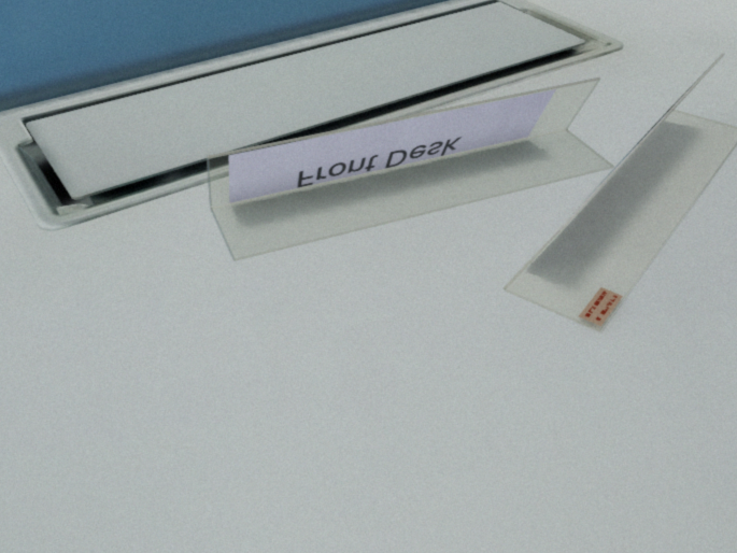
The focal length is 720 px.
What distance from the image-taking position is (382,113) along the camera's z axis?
1.742 ft

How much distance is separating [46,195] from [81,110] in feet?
0.361

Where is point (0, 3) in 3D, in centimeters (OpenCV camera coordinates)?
(-24.4, -18.1, 48.9)

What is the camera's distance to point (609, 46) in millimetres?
611

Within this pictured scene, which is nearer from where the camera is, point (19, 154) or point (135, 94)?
point (19, 154)

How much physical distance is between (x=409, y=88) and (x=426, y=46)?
0.266ft

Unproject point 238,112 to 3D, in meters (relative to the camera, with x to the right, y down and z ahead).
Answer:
(-0.093, -0.117, 0.521)

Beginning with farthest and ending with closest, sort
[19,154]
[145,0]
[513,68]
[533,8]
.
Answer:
[533,8] > [513,68] > [145,0] > [19,154]

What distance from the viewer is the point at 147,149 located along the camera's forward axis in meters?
0.481

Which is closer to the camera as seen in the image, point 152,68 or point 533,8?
point 152,68

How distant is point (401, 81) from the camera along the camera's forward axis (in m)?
0.560

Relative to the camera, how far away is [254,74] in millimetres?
569

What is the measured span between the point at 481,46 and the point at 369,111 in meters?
0.140

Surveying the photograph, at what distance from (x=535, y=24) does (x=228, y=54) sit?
0.271m

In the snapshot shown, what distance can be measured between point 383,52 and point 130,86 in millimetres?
203

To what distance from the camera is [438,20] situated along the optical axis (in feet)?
2.149

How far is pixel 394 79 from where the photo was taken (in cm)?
56.3

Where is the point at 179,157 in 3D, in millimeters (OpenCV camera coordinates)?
(-123, -77, 472)

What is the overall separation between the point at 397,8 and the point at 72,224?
384mm

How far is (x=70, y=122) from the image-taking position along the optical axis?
510 millimetres

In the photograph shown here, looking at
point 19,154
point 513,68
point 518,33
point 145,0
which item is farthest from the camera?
point 518,33

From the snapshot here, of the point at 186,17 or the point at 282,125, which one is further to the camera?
the point at 186,17

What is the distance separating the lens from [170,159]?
470mm
